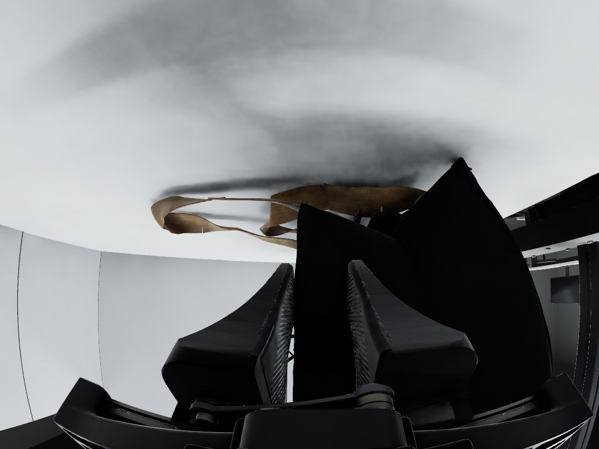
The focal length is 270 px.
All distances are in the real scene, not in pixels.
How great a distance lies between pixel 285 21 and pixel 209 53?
1.07 inches

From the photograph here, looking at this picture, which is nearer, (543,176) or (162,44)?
(162,44)

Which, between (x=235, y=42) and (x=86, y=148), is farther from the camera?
(x=86, y=148)

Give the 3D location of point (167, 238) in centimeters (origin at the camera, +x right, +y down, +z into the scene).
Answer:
(-24.4, 2.6, 46.6)

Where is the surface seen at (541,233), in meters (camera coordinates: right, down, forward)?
(0.339, 0.013, 0.277)

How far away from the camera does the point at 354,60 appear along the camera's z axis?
0.242 ft

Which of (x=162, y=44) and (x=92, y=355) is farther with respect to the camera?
(x=92, y=355)

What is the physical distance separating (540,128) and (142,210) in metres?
0.343

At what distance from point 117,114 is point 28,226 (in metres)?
0.702

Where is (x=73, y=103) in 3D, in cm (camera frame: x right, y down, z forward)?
(-10.3, -5.3, 8.5)

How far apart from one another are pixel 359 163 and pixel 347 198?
0.038 m

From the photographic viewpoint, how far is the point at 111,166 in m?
0.155

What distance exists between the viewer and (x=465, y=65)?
0.067 meters

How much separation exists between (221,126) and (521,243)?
44.0cm

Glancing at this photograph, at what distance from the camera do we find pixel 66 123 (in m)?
0.098

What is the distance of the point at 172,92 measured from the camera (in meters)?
0.089

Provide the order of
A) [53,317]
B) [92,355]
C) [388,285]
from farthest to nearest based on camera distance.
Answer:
1. [92,355]
2. [53,317]
3. [388,285]

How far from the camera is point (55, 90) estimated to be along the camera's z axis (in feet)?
0.243

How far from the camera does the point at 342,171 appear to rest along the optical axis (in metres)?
0.161

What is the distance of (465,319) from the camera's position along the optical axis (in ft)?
0.329

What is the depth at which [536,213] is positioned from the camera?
360mm

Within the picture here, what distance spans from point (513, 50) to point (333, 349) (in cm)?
13.2

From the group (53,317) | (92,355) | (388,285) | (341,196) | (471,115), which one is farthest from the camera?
(92,355)
